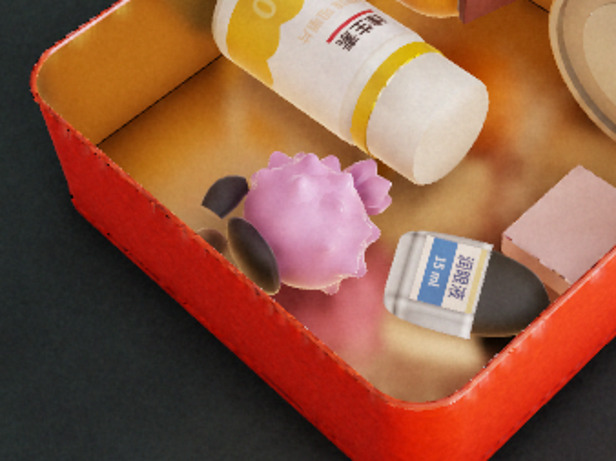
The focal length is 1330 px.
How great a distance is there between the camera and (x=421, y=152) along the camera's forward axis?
16.42 inches

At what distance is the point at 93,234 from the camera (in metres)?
0.446

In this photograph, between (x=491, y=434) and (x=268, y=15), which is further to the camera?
(x=268, y=15)

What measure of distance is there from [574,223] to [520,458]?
0.253 feet

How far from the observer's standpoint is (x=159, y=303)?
428 mm

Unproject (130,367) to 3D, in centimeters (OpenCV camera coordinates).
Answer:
(-5.5, 4.2, 41.5)

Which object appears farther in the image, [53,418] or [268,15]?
[268,15]

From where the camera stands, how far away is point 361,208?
0.400 m

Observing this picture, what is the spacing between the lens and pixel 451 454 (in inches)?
14.33

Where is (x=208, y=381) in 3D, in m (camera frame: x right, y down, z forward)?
(-0.030, 0.046, 0.410)

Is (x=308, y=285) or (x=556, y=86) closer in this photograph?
(x=308, y=285)

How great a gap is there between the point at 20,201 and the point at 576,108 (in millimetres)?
192

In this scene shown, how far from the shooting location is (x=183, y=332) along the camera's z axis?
42.1 centimetres

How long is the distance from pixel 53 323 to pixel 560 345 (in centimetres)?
16.1

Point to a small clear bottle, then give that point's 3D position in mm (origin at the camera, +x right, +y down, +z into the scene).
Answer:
(418, 270), at (33, 12, 404)

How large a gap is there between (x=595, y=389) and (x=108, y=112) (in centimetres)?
18.6

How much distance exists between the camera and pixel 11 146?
0.471 meters

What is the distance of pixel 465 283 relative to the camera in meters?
0.401
